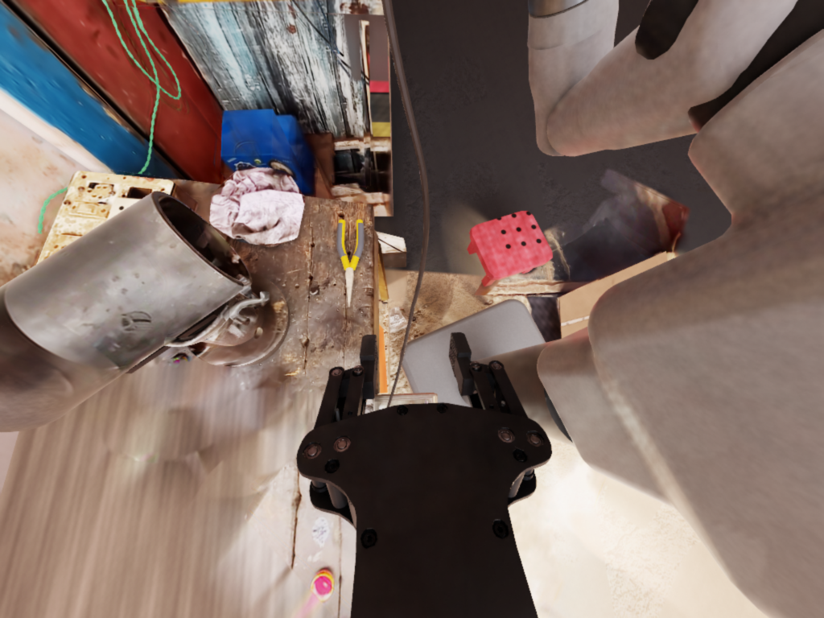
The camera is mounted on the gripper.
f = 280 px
the cylindrical machine housing at (51,322) L-R distance from jaws (cm; positive means right) = -28.1
pixel (604,451) offset left or right of the fingertips (cm; count right as positive) = +21.4
sideways alignment to pixel (544,73) (cm; use signs: + is right) = +18.2
pixel (92,299) distance from fingertips (cm) = 26.5
fingertips to the cylindrical machine housing at (51,322) along approach axis (cm) = 7.0
